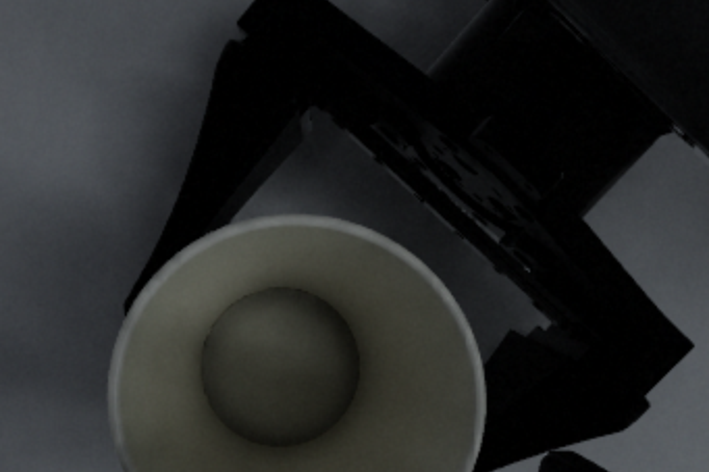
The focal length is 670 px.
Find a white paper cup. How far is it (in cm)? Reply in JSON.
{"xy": [296, 456], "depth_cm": 20.4}
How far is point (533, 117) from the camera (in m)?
0.15
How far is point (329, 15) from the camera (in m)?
0.17
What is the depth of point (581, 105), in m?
0.15
